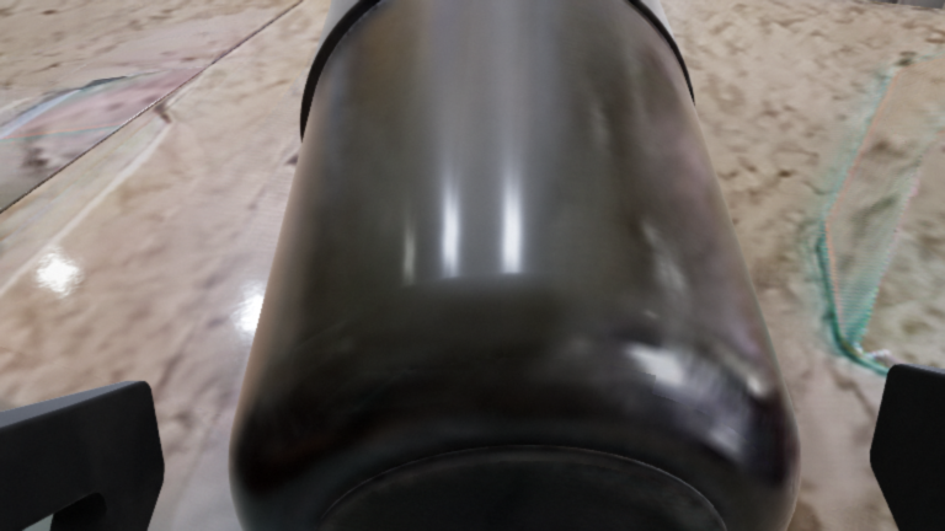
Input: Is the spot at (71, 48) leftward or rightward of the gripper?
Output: left
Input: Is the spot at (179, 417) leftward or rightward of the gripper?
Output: left
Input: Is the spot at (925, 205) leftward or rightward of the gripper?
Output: right
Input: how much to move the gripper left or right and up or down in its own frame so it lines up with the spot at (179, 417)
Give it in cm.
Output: left: 6.1 centimeters; down: 2.8 centimeters
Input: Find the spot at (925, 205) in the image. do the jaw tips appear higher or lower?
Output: lower
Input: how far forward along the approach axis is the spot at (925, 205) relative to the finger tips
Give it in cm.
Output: 11.0 centimeters
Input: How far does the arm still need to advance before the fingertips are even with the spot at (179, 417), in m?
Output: 0.044 meters
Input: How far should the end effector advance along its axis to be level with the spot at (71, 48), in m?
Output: 0.205 meters
